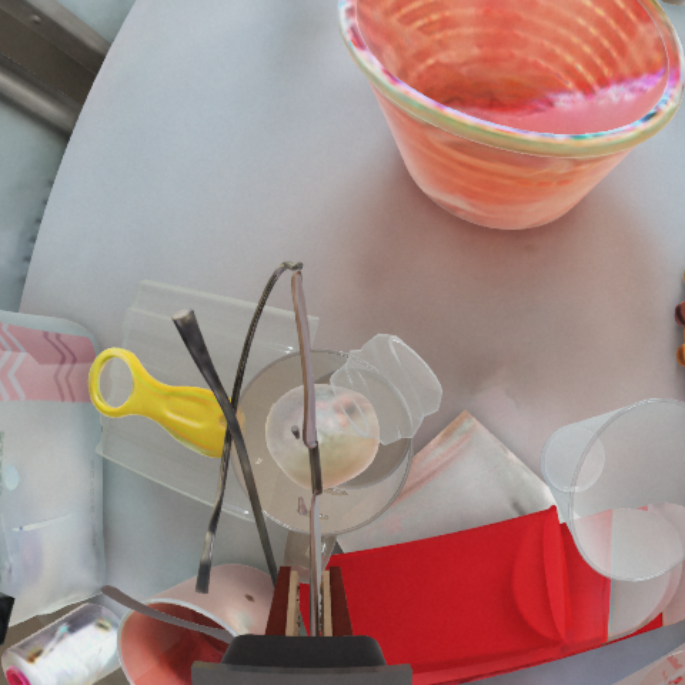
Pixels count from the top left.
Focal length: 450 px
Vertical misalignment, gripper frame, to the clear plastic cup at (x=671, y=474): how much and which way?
0.016 m up
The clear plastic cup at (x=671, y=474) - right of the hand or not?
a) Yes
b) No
a
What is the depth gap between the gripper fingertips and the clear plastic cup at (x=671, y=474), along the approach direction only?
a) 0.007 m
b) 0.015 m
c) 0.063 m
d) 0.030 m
d
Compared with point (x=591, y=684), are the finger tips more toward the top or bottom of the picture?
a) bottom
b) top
b
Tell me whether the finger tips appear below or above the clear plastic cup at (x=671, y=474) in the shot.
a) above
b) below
b
